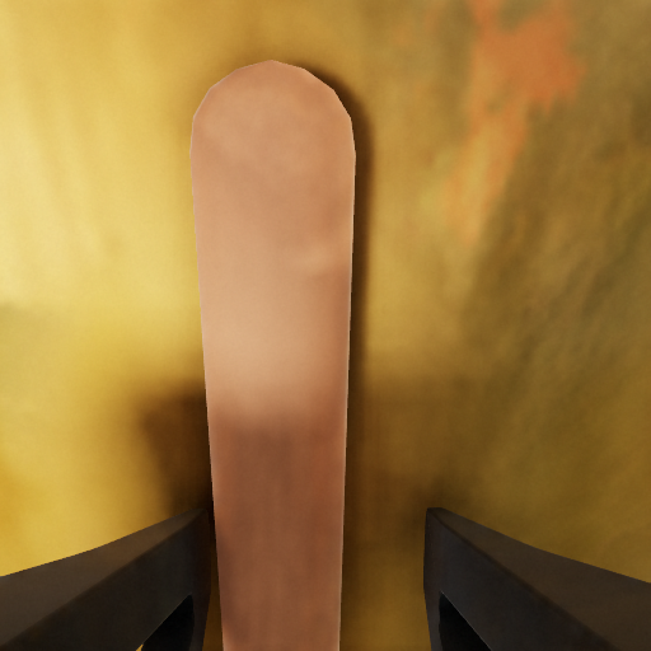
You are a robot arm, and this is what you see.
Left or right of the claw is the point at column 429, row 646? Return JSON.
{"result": "right"}
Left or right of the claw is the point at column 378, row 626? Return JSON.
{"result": "right"}
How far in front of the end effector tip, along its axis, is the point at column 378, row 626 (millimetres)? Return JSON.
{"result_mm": 6}
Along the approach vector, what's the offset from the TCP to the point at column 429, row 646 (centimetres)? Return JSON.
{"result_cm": 0.7}
